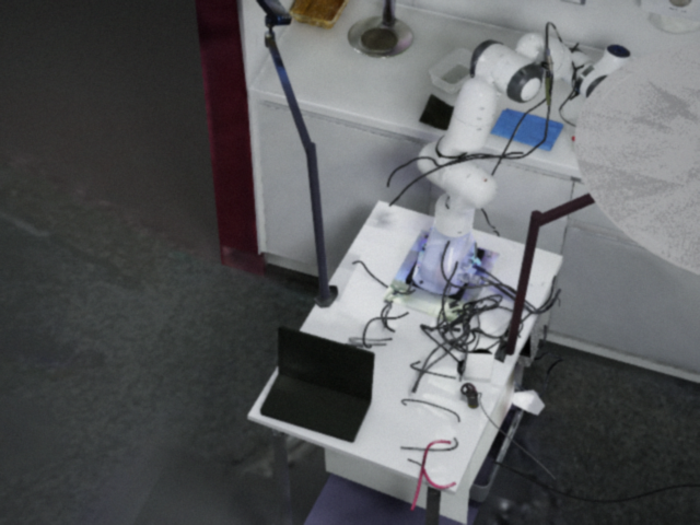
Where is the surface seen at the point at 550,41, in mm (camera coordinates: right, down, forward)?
(537, -593, 3551)

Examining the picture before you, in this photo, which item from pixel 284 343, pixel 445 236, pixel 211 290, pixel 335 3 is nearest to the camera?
pixel 284 343

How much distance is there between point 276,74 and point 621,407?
5.311 ft

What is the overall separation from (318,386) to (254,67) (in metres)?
1.175

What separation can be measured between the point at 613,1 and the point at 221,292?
1731mm

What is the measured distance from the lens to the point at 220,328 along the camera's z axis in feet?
15.575

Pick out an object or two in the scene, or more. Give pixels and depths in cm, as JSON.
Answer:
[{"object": "round metal plate", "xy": [380, 43], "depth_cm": 439.5}, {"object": "laptop", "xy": [323, 366], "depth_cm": 356.0}]

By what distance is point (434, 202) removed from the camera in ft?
14.226

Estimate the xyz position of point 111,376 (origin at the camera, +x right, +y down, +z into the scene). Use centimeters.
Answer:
(-82.9, 39.6, 460.2)

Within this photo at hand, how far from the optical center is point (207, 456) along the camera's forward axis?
4383mm

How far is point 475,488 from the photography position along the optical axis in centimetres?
403.8

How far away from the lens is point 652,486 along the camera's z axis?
4.313 meters

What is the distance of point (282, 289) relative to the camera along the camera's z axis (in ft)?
15.988

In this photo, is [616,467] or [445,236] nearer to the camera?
[445,236]

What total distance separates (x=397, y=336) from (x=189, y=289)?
4.358 ft

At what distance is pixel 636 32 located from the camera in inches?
168.88

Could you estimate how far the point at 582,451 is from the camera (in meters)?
4.403

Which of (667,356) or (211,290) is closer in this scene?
(667,356)
